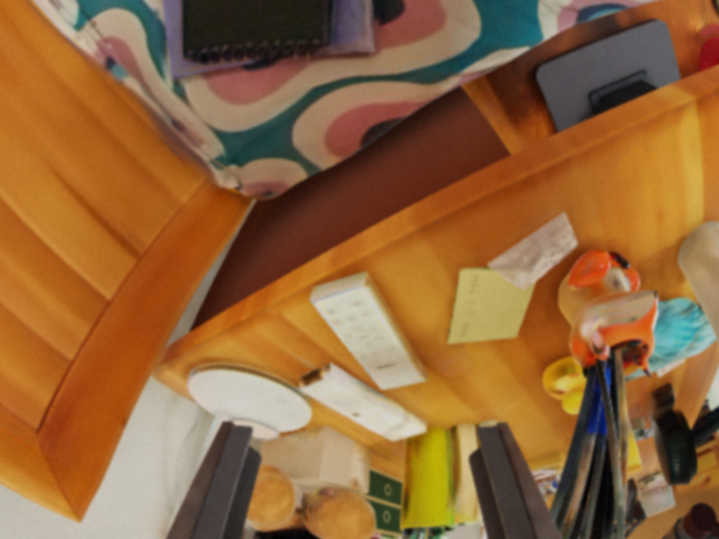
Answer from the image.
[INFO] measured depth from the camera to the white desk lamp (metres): 0.36
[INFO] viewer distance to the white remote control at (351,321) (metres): 0.26
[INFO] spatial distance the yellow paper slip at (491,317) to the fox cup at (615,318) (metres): 0.10
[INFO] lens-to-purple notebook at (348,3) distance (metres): 0.27
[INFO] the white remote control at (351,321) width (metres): 0.05
